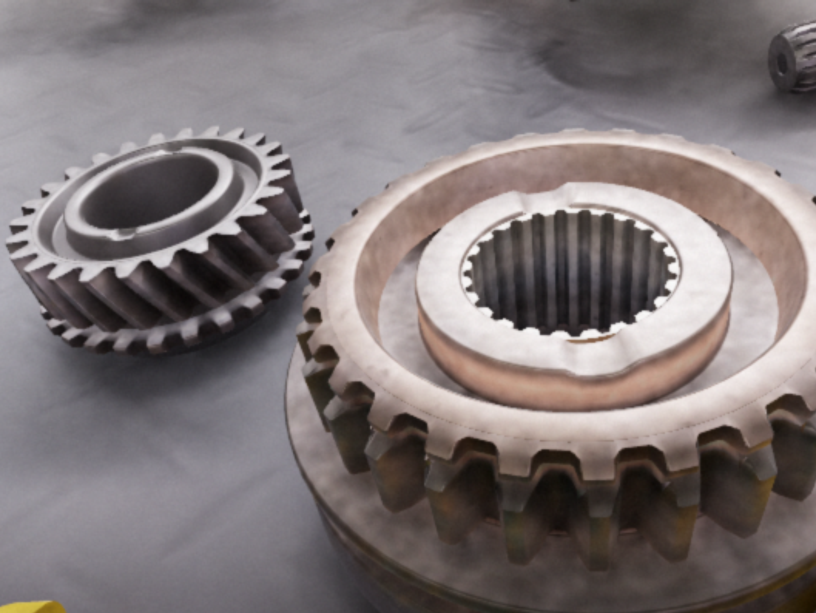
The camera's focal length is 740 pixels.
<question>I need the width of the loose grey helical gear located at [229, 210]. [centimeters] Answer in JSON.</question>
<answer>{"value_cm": 6.3}</answer>
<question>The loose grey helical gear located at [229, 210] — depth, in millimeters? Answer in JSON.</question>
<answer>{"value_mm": 168}</answer>
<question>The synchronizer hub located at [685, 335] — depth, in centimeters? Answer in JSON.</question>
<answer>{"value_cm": 8.4}</answer>
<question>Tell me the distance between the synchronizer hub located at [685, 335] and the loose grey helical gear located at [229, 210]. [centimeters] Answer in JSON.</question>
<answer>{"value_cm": 11.5}</answer>
